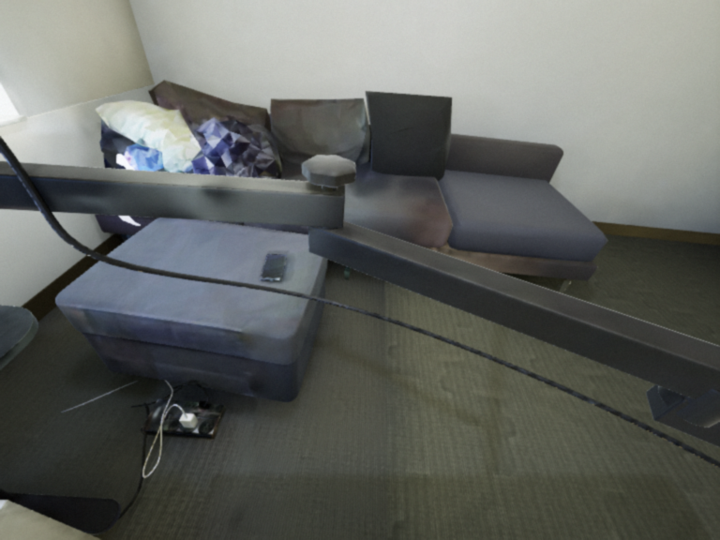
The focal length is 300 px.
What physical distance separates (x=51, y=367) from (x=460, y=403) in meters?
1.681

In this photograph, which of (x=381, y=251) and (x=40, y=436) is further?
(x=40, y=436)

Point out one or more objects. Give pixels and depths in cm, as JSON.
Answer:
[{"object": "phone", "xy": [273, 263], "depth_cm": 116.9}]

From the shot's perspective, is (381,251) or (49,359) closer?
(381,251)

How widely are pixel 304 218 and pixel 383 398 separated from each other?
1198 mm

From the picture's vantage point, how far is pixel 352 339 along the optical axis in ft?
4.808

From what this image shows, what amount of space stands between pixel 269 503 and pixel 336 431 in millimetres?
295

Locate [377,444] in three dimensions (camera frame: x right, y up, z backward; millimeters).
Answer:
(63, -636, -1106)

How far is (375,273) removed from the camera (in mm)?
200

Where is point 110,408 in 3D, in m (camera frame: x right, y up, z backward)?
(-0.931, -0.515, -1.133)

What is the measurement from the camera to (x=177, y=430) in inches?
41.76

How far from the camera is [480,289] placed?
171 mm

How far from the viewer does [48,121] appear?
1.373 meters

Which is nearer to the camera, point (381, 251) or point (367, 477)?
point (381, 251)

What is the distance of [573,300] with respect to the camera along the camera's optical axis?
16.7 centimetres

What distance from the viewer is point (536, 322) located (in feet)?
0.547

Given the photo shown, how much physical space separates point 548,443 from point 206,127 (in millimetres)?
2199

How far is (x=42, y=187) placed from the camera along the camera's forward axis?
176 millimetres
